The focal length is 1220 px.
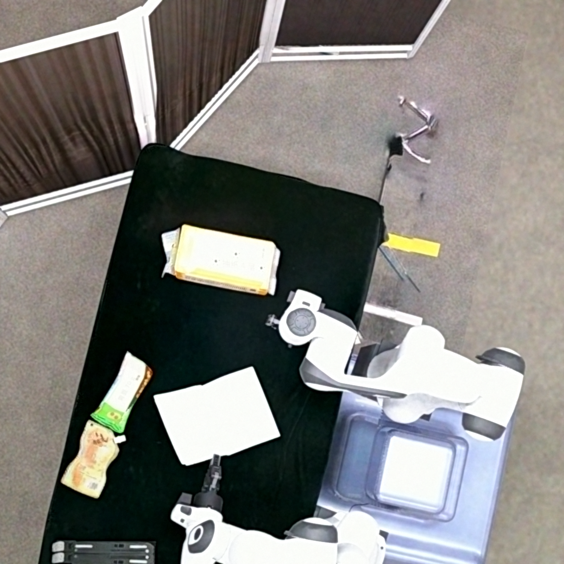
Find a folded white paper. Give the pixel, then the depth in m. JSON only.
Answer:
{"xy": [228, 420], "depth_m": 3.349}

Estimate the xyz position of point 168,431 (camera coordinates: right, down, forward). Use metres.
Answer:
(-0.304, 0.401, 3.268)

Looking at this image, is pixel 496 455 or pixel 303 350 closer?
pixel 303 350

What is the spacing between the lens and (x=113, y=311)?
3404mm

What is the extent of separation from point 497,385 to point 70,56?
3.912 feet

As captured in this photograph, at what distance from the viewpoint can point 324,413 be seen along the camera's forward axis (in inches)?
134.71

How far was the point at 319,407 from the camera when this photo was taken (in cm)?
342.2

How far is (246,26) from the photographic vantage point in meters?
3.601

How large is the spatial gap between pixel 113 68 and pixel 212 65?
0.861 m

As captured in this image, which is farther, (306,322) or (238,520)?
(238,520)

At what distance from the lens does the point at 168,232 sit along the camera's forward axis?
3402 millimetres

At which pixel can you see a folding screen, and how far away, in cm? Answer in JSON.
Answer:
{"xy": [136, 68], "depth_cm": 278.8}

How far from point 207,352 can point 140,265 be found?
0.309 meters

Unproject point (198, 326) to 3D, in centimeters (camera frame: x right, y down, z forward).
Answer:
(-23.3, 12.4, 341.7)

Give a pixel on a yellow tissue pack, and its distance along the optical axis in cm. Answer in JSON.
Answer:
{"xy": [201, 257], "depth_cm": 337.1}

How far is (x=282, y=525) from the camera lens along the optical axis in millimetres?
3386

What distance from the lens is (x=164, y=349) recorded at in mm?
3405

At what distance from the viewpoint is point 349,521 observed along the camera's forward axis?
302.8 cm

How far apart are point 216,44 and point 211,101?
0.677 m

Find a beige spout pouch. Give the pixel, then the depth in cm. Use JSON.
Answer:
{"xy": [97, 437], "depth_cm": 334.8}

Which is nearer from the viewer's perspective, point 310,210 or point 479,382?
point 479,382
